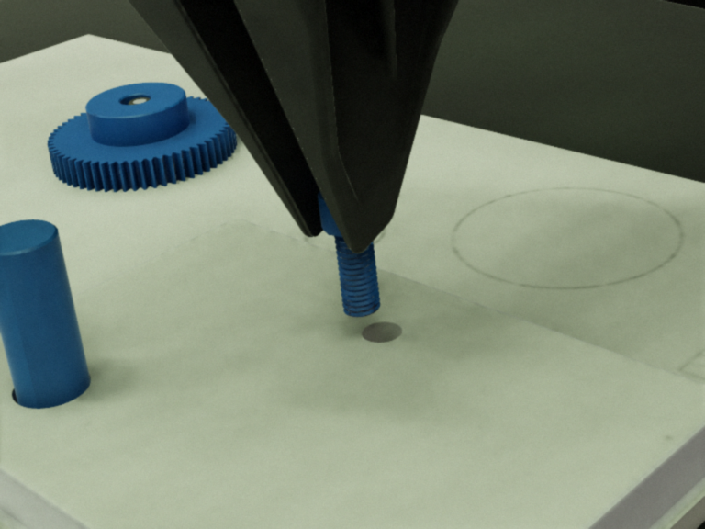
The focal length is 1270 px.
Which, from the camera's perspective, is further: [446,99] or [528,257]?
[446,99]

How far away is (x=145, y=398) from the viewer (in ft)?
0.879

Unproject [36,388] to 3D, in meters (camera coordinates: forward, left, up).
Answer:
(0.267, 0.067, -0.026)

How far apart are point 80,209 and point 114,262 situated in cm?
4.3

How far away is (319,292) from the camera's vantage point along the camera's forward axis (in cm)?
30.3

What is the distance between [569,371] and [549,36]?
29.2 cm

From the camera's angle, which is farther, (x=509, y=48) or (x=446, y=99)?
(x=509, y=48)

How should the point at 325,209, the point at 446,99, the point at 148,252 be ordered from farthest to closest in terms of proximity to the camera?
the point at 446,99 → the point at 148,252 → the point at 325,209

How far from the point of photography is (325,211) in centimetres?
26.4

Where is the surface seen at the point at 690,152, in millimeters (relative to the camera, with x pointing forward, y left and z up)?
(407, -109, 36)

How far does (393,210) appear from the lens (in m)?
0.265

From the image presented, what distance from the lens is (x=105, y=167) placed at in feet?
1.320

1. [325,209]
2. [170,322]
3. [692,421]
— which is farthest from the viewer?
[170,322]

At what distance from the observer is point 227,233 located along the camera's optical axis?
13.27 inches

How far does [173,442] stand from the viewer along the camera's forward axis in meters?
0.252

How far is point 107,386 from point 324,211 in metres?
0.061

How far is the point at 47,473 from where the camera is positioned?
0.247 meters

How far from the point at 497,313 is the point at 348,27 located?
3.21 inches

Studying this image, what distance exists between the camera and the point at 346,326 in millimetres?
287

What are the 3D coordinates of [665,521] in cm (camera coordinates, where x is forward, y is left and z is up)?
(23.8, -5.9, -4.8)

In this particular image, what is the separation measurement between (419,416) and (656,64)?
0.903 ft

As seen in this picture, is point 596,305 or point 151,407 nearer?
point 151,407

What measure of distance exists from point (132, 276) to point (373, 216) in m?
0.085
